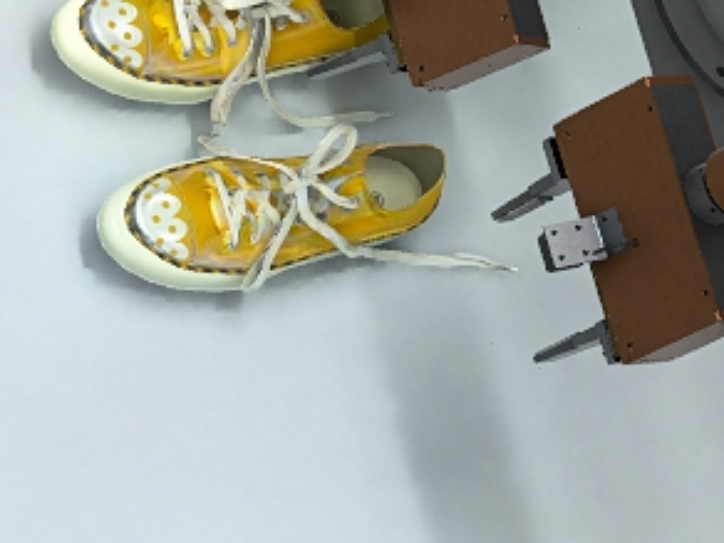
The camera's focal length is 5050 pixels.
Question: Tell me if point (722, 70) is nearer to the camera than 700 cm.
Answer: yes

Question: For this image, is the yellow sneaker seen at (154, 236) less than 600 cm away from the camera?
Answer: yes

Question: I want to know how far point (187, 422) is from the camera. A rough figure will do.
Answer: about 322 cm

Question: Depth estimate for point (236, 16), please. A rough figure will do.
Answer: about 327 cm

Question: What's the range from the camera to point (648, 375)? A rough figure will do.
Answer: about 339 cm

Question: i need the depth for point (509, 529)
A rough figure will do.
Answer: about 331 cm

Question: I'd like the distance from the camera to point (11, 207). A rough figure will do.
Answer: about 321 cm

Question: Give me the range from the camera to point (576, 457). A rough figure will do.
Answer: about 335 cm

